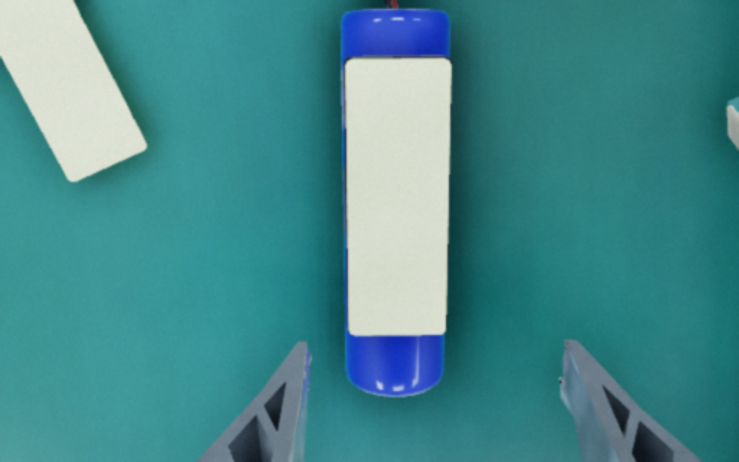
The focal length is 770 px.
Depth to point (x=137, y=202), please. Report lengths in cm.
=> 14.1
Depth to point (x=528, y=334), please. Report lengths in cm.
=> 14.8
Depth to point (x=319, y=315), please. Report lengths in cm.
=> 14.7
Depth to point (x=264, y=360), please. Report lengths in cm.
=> 14.9
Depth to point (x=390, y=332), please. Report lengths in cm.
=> 12.4
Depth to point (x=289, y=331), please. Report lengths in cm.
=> 14.8
